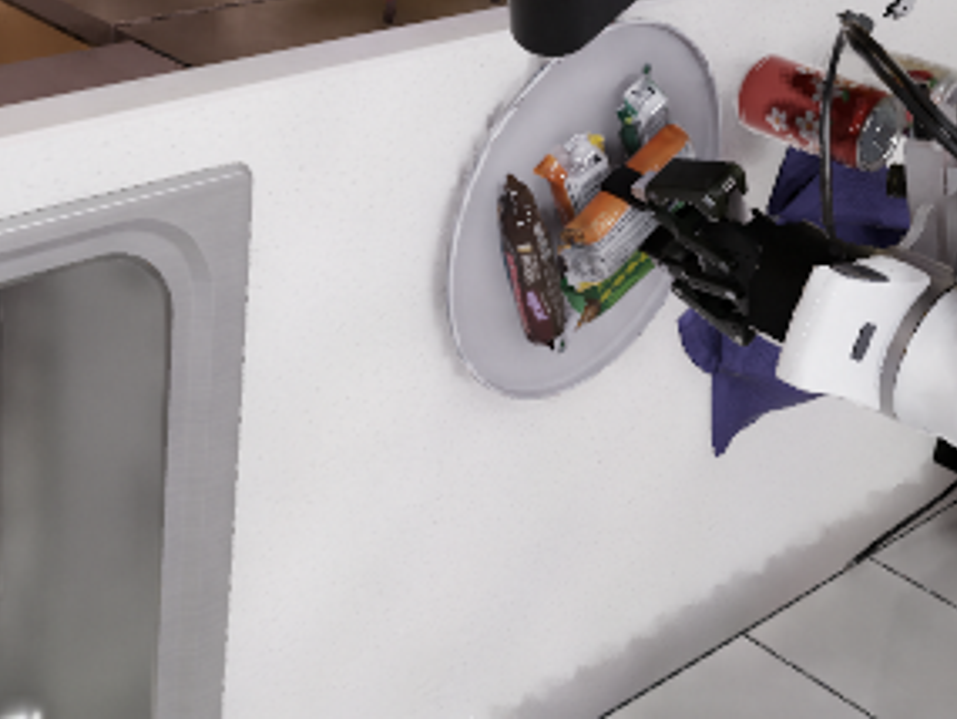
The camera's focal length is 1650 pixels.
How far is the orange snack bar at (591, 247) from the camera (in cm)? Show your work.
True size ≈ 5.8 cm
Endpoints: (564, 275), (630, 208)
Apparent size = √((630 - 564)² + (275 - 208)²) = 94 px
Depth = focal length × true size / apparent size = 1650 × 5.8 / 94 = 101.8 cm
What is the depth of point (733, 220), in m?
0.941
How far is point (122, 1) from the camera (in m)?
1.097
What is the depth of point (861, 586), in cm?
155.7
